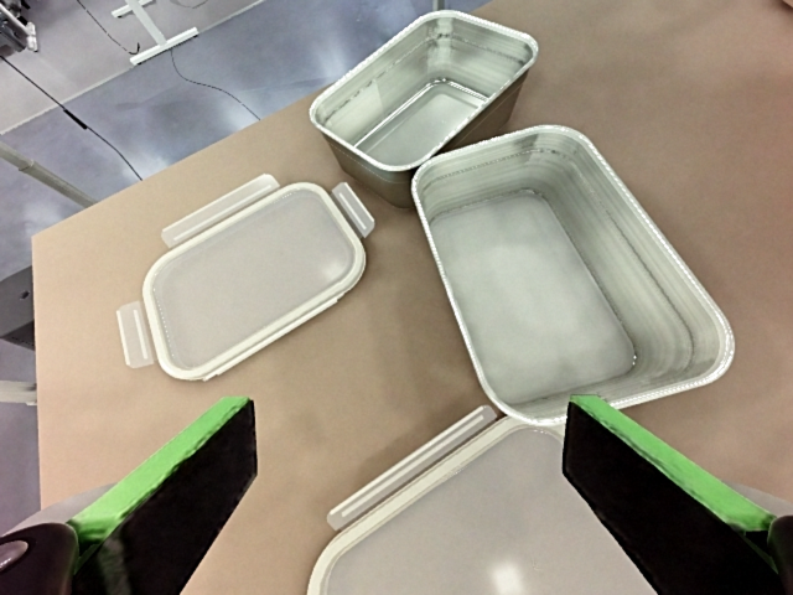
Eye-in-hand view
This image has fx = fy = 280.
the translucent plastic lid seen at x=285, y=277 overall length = 9.1 in
